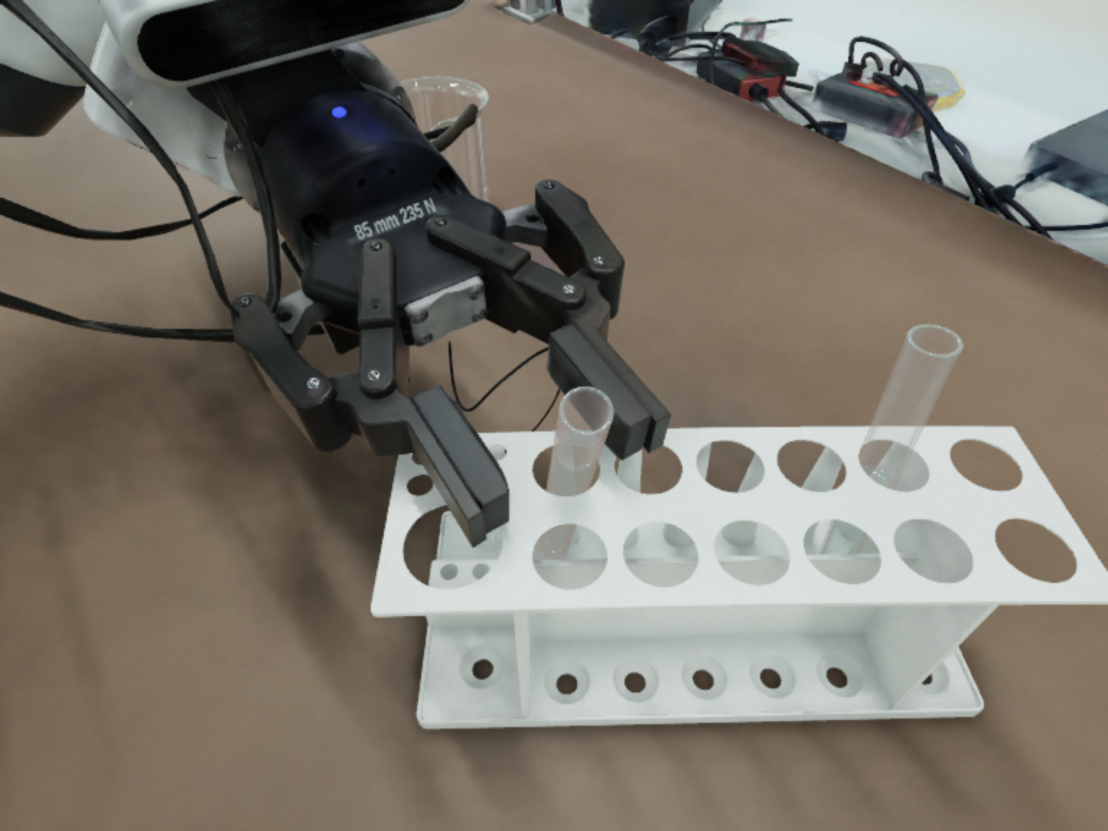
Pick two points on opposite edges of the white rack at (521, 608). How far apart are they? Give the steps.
True size ≈ 22.4 cm
Edge pixels: (375, 582), (1103, 566)
Size in the image = √((1103 − 375)² + (582 − 566)²) = 728 px
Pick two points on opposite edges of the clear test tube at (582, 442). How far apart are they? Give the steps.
True size ≈ 1.4 cm
Edge pixels: (554, 438), (602, 446)
Size in the image = √((602 − 554)² + (446 − 438)²) = 49 px
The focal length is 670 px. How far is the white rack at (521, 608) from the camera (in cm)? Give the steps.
Depth = focal length × true size ÷ size in the image = 670 × 22.4 ÷ 728 = 20.6 cm
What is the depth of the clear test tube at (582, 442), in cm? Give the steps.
Depth = focal length × true size ÷ size in the image = 670 × 1.4 ÷ 49 = 19.1 cm
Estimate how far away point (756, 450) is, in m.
0.237
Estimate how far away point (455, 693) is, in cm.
27.1
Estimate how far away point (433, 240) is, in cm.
25.3
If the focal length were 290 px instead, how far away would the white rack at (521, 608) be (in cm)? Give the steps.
Depth = focal length × true size ÷ size in the image = 290 × 22.4 ÷ 728 = 8.9 cm
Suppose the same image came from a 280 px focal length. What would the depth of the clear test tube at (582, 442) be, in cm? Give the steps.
Depth = focal length × true size ÷ size in the image = 280 × 1.4 ÷ 49 = 8.0 cm
